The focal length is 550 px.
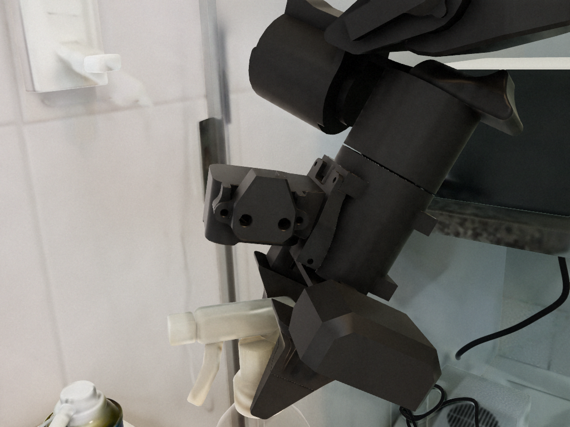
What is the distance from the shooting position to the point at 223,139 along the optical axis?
2.459 feet

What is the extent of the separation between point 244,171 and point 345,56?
81mm

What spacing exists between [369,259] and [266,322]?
7.4 centimetres

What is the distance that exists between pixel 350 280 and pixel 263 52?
14.1 centimetres

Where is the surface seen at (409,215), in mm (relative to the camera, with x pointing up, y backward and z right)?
(-1, -283, 64)

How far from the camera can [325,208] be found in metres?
0.273

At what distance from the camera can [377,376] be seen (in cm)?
22.7

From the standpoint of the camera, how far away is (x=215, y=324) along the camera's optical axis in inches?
12.05

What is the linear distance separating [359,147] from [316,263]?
63 mm

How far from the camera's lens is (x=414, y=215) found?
0.939ft

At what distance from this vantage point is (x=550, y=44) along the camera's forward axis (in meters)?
1.771

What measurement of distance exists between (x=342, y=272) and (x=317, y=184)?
4.8 centimetres

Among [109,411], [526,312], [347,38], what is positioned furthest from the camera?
[526,312]

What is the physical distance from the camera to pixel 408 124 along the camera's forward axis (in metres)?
0.271

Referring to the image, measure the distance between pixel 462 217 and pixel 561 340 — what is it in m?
1.302

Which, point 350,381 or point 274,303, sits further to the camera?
point 274,303

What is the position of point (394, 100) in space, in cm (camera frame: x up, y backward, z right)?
(5.6, -27.5, 5.5)

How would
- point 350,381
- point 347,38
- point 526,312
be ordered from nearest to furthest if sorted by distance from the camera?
1. point 350,381
2. point 347,38
3. point 526,312

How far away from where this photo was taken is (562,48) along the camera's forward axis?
69.02 inches

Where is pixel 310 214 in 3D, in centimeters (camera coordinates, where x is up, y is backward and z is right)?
(0.0, -27.5, 1.3)

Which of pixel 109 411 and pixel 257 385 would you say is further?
pixel 109 411

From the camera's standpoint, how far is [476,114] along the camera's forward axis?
27.7 cm

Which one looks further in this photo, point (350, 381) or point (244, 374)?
point (244, 374)
